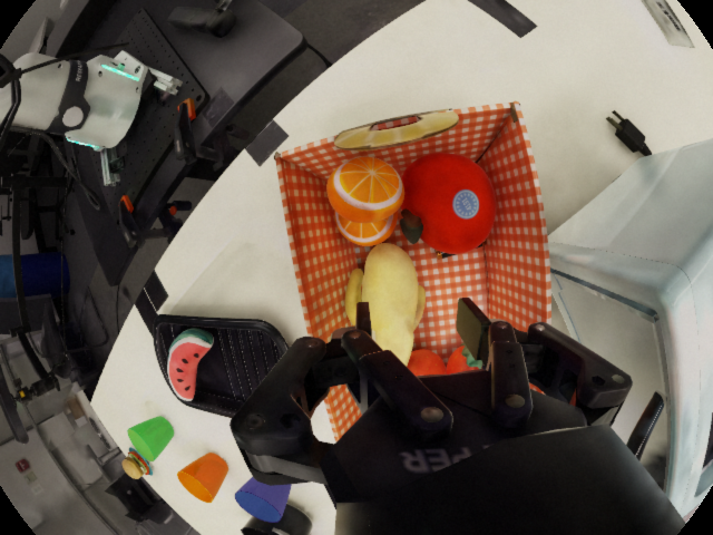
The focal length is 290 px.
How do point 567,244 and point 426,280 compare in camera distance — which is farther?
point 426,280

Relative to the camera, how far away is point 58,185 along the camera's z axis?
1.403 feet

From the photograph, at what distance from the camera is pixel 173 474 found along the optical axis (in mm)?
480

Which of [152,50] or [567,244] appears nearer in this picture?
[567,244]

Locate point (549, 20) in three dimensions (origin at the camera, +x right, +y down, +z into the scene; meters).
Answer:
(0.234, -0.299, 0.198)

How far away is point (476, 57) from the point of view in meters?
0.23

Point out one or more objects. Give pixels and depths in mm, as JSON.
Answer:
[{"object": "watermelon toy", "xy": [182, 375], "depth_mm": 322}, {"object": "orange cup", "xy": [210, 477], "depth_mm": 348}, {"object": "orange slice toy", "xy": [370, 192], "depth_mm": 195}, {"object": "red toy fruit", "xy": [445, 204], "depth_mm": 189}]

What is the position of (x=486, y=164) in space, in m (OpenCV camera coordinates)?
(0.109, -0.087, 0.215)

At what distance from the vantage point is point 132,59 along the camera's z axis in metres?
0.31

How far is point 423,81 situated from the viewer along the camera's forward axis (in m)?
0.25

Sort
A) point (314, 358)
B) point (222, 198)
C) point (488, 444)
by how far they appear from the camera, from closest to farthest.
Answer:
point (488, 444), point (314, 358), point (222, 198)

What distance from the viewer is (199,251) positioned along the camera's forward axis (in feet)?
1.12

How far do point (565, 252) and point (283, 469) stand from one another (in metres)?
0.21

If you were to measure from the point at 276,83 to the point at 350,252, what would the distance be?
1180 millimetres

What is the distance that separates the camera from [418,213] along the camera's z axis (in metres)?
0.22

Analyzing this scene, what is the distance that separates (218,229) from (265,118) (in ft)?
3.29

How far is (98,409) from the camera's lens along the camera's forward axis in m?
0.54

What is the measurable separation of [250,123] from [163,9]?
794mm
